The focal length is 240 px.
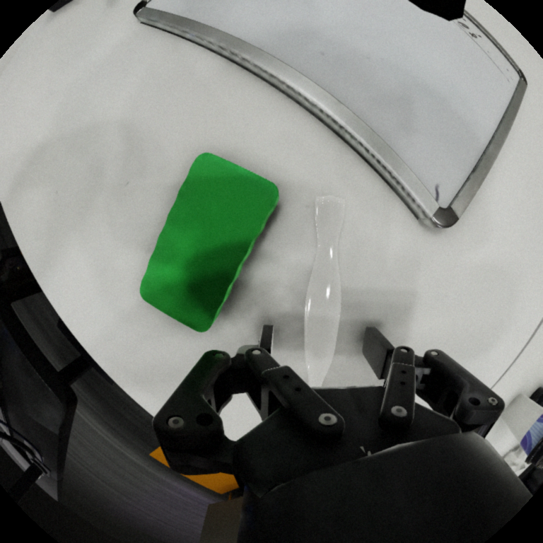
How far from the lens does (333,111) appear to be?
0.397ft

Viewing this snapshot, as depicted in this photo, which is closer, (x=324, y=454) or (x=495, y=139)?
(x=324, y=454)

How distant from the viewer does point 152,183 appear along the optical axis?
14.8cm

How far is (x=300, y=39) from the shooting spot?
113mm

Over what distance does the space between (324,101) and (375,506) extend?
17.5 cm

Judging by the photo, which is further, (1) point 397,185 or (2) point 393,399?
(1) point 397,185

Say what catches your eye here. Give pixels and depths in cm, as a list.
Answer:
- green board eraser [212,223]: 13.3 cm
- clear spoon [323,327]: 15.2 cm

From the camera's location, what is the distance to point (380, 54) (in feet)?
0.367

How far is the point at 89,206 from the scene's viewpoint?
0.152 meters

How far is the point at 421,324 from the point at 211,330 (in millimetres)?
163

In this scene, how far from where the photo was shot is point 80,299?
168mm

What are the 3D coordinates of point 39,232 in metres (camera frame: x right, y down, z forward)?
(-0.238, -0.040, 0.158)

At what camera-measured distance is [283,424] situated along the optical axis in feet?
0.224

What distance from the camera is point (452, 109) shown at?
11.6 cm

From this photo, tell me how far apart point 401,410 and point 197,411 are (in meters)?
0.069

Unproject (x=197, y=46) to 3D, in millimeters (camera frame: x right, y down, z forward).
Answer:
(-60, -183, 124)

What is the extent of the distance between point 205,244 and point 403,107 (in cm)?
16.5
